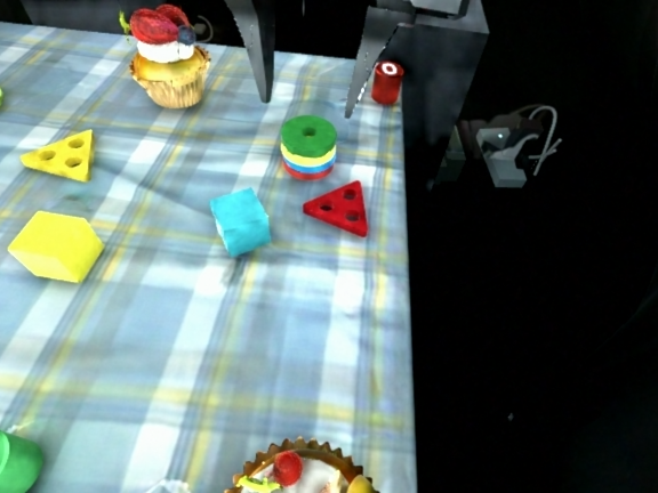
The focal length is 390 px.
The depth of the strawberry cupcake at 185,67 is 33.9 centimeters.
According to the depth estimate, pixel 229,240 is 25.7 centimeters from the camera.
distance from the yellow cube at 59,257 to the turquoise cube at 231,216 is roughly 9.9 centimeters
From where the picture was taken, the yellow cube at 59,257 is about 23.4 centimeters away.
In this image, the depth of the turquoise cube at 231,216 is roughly 25.6 centimeters.
